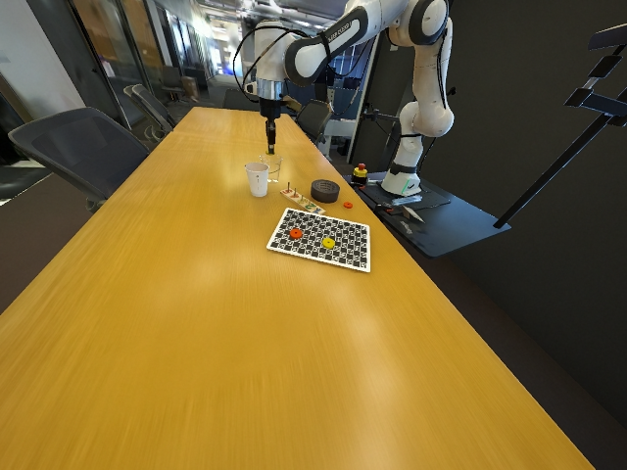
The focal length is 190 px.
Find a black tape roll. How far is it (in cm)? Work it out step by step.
Location: (322, 186)
Edges: (310, 188), (338, 194)
Size in the image = sqrt((338 - 310)**2 + (194 - 188)**2) = 29 px
Real size ~ 11.7 cm
Distance = focal length * real size / size in the image = 190 * 11.7 / 29 = 76.7 cm
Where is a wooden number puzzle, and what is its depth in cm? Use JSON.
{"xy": [316, 211], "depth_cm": 69.5}
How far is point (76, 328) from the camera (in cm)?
33.7
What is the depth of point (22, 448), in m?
0.235
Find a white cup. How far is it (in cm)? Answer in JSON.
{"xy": [254, 173], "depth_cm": 66.4}
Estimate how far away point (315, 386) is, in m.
0.317
